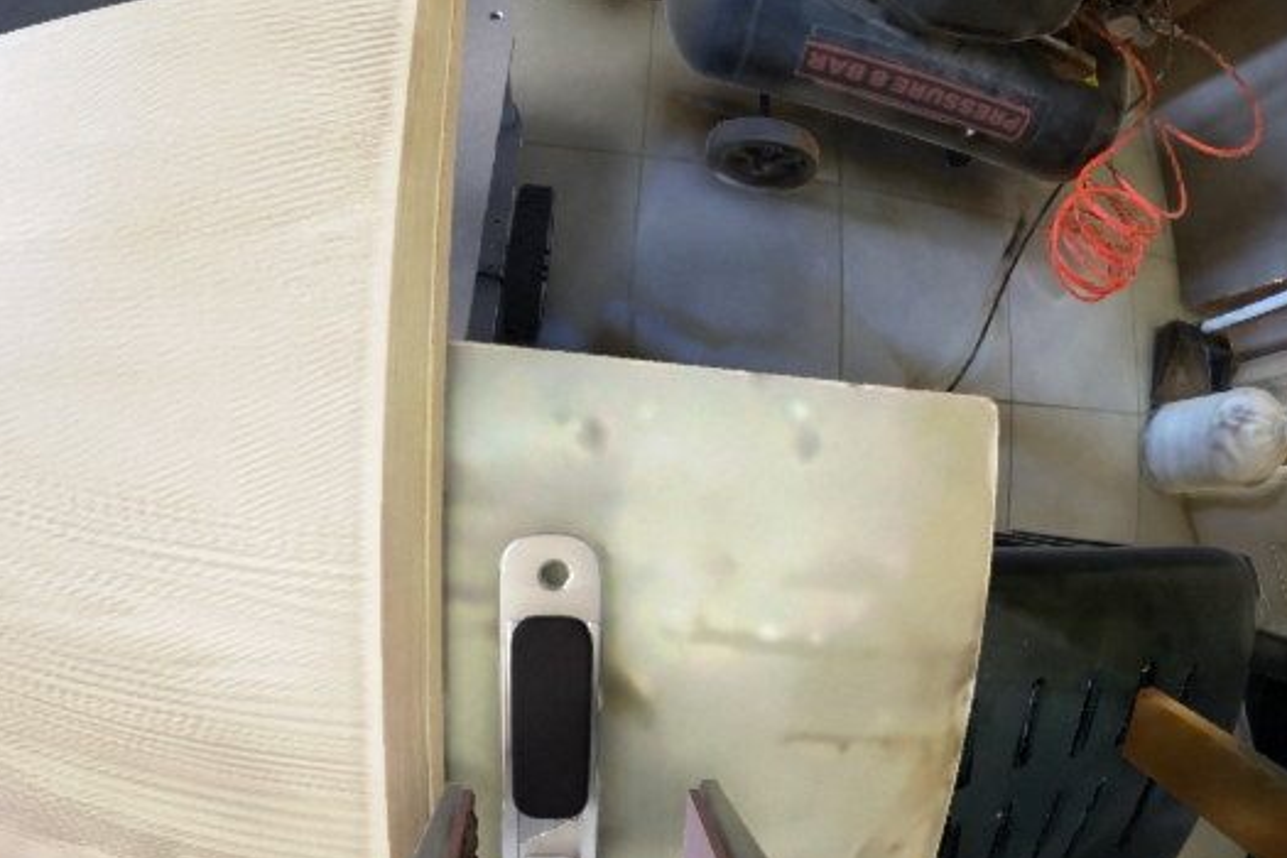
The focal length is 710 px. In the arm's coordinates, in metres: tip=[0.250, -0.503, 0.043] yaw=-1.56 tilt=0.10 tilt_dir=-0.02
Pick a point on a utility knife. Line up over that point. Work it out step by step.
Utility knife: at (540, 817)
Spot straight below the gripper: (579, 814)
Gap right in the image ≈ -0.009 m
Gap up in the image ≈ -0.001 m
Image right, in the arm's axes = (cos(yaw), sin(yaw)) = (cos(-1.56), sin(-1.56)) = (0.011, -1.000)
Image up, in the arm's axes = (-sin(yaw), cos(yaw)) = (1.000, 0.011)
Move = gap right × image right + gap up × image up = -0.009 × (0.011, -1.000) + (-0.001) × (1.000, 0.011) = (-0.001, 0.009) m
Goal = tip + move = (0.250, -0.503) + (-0.001, 0.009) = (0.249, -0.494) m
Length of the move = √((-0.001)² + 0.009²) = 0.009 m
Already lined up (within 0.02 m)? 0.009 < 0.02, so yes
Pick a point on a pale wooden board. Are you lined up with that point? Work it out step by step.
Pale wooden board: at (128, 542)
Spot straight below the gripper: (579, 814)
Gap right in the image ≈ -0.107 m
Gap up in the image ≈ 0.059 m
Image right, in the arm's axes = (cos(yaw), sin(yaw)) = (cos(-1.56), sin(-1.56)) = (0.011, -1.000)
Image up, in the arm's axes = (-sin(yaw), cos(yaw)) = (1.000, 0.011)
Move = gap right × image right + gap up × image up = -0.107 × (0.011, -1.000) + 0.059 × (1.000, 0.011) = (0.058, 0.108) m
Goal = tip + move = (0.250, -0.503) + (0.058, 0.108) = (0.308, -0.395) m
Length of the move = √(0.058² + 0.108²) = 0.123 m
Lined up (within 0.02 m)? 0.123 ≥ 0.02, so no
